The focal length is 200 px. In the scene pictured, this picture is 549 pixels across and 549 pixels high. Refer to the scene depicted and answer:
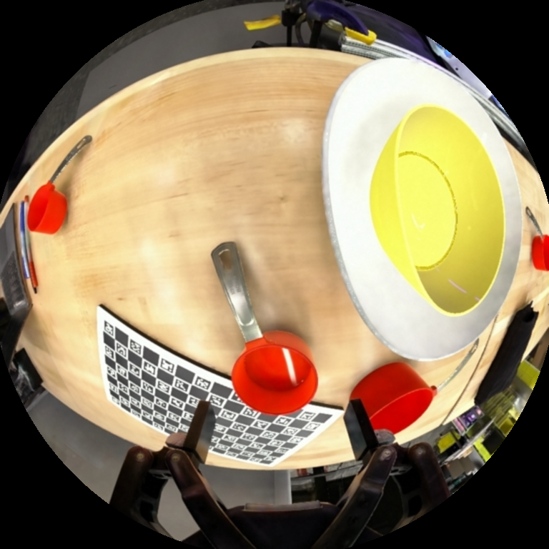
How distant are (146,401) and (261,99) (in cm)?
34.8

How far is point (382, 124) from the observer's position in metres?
0.081

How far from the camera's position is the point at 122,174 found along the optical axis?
121mm

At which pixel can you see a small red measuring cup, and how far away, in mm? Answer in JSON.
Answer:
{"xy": [63, 212], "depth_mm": 116}

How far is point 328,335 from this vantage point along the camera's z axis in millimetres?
157

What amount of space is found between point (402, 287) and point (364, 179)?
75mm

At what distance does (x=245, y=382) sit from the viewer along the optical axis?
145mm

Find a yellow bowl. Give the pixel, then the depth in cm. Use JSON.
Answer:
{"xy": [425, 178], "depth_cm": 9.6}

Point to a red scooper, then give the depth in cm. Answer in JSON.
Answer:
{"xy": [400, 402], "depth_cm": 17.1}

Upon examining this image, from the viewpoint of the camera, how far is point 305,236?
13.6 cm

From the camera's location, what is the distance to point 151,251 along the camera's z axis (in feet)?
0.454

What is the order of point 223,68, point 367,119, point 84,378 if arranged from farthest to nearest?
1. point 84,378
2. point 223,68
3. point 367,119

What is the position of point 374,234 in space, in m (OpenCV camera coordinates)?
(0.066, -0.026, 0.116)

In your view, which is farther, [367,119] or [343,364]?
[343,364]

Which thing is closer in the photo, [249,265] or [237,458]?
[249,265]

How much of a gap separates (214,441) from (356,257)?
0.970 feet

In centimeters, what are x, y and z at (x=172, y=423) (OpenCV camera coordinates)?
(-14.1, 20.7, 18.9)

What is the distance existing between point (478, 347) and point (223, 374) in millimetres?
380

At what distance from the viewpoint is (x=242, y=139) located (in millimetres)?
118

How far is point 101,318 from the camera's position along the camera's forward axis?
0.490ft
